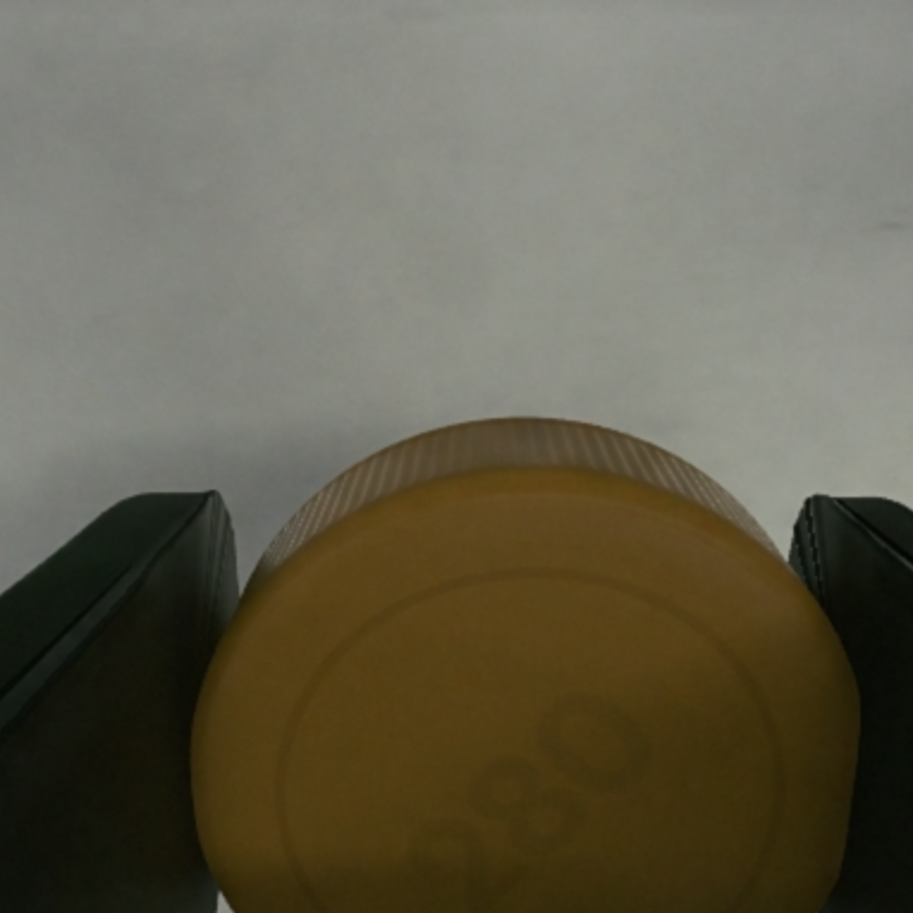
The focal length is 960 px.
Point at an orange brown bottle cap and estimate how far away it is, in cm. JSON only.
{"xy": [639, 722], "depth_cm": 5.3}
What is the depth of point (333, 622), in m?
0.051
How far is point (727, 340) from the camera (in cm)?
19.2
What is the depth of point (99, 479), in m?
0.199
